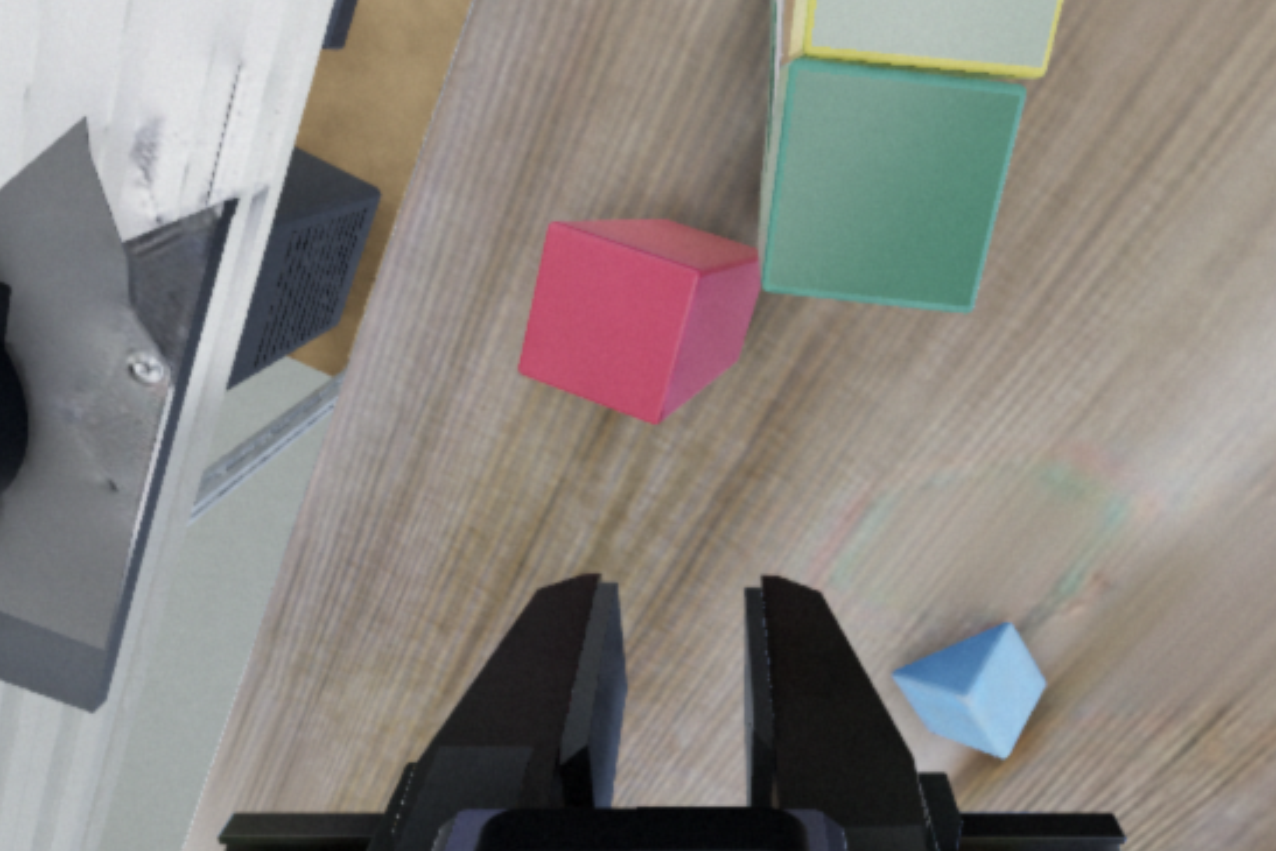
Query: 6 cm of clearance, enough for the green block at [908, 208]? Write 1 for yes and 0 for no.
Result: 1
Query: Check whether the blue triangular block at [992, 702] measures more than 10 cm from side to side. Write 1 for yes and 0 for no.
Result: 0
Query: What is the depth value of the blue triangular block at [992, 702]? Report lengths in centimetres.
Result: About 22.1 cm
